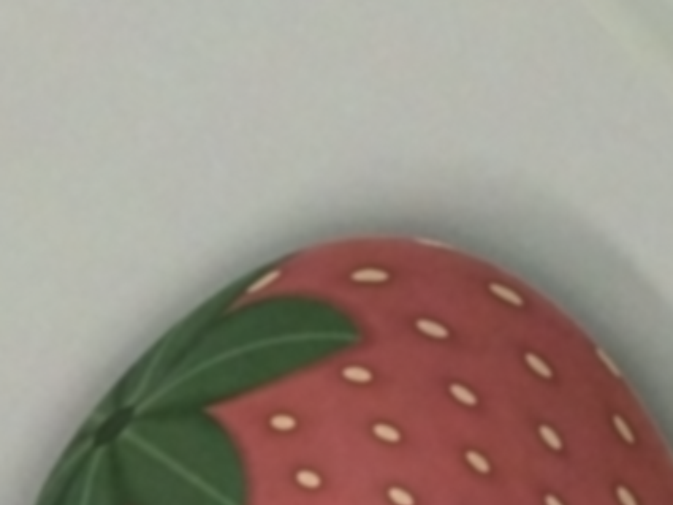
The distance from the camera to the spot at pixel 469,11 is 65 cm.
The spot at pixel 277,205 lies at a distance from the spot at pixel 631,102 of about 3 cm.
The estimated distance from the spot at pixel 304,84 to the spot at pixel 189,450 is 5 cm.
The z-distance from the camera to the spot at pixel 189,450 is 61 cm.
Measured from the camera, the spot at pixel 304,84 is 65 cm away.
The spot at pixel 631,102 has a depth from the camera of 64 cm.
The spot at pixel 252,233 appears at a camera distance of 65 cm.
